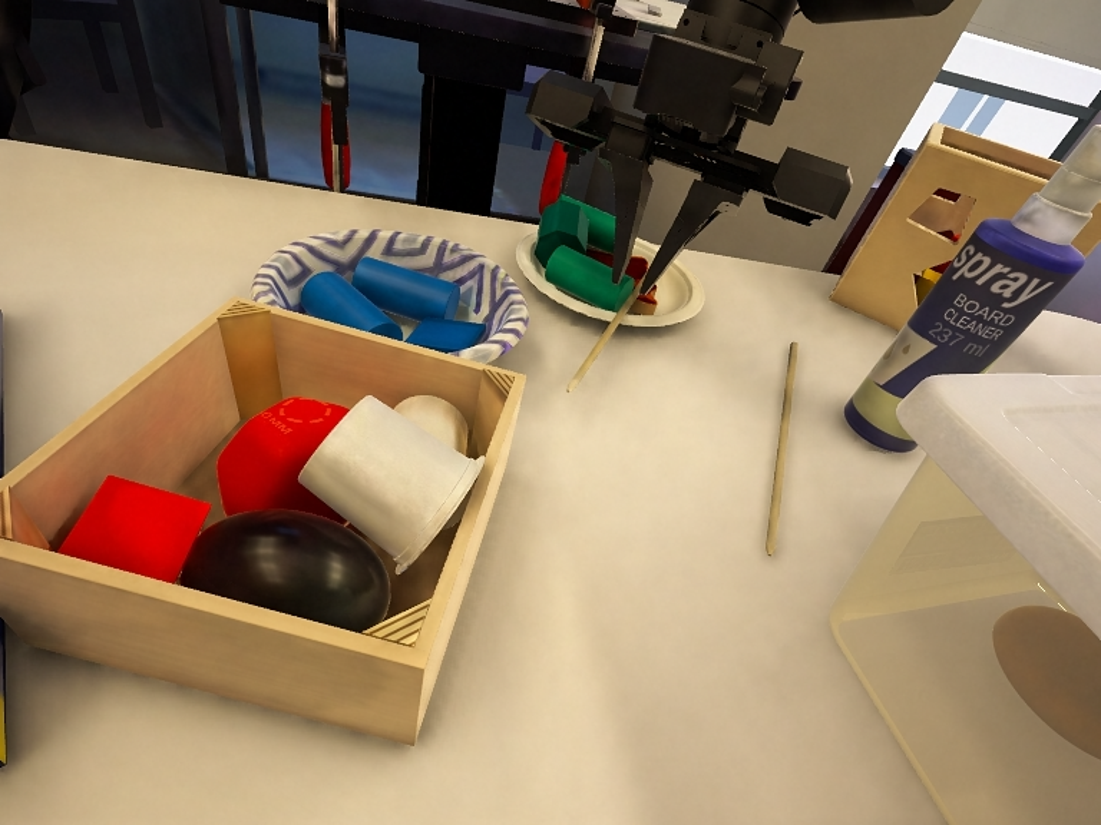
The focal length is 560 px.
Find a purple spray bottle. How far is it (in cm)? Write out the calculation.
Location: (1008, 254)
Endpoints: (933, 286), (1004, 351)
Apparent span = sqrt((1004 - 933)^2 + (351 - 286)^2) = 96 px
Actual span ≈ 5.1 cm
Distance = focal length * actual span / apparent span = 560 * 5.1 / 96 = 29.8 cm
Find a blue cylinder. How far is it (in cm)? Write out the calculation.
Location: (400, 291)
Endpoints: (352, 276), (457, 308)
Apparent span = sqrt((457 - 352)^2 + (308 - 276)^2) = 110 px
Actual span ≈ 6.4 cm
Distance = focal length * actual span / apparent span = 560 * 6.4 / 110 = 32.6 cm
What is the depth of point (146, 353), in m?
0.290
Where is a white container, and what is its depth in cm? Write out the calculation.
Location: (427, 484)
Endpoints: (333, 429), (447, 520)
Apparent span = sqrt((447 - 333)^2 + (520 - 429)^2) = 146 px
Actual span ≈ 4.5 cm
Distance = focal length * actual span / apparent span = 560 * 4.5 / 146 = 17.3 cm
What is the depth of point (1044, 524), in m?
0.145
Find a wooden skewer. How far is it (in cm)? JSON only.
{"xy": [597, 350], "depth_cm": 33.6}
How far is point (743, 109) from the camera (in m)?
0.261
